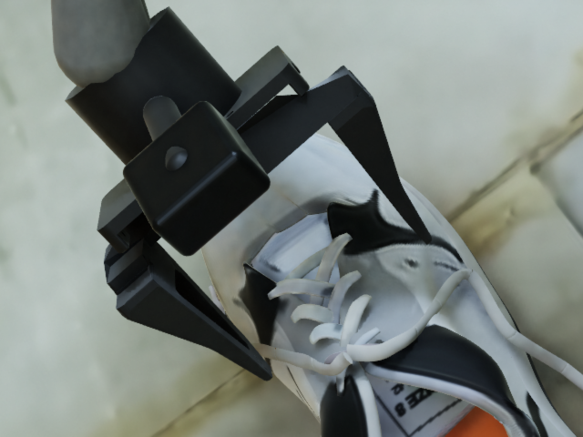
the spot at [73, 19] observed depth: 59.0 cm
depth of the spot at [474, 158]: 76.7 cm
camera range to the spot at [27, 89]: 91.1 cm
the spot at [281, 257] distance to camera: 71.2 cm
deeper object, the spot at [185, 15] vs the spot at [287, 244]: the spot at [185, 15]
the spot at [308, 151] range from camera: 74.4 cm
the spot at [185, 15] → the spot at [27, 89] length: 10.8 cm
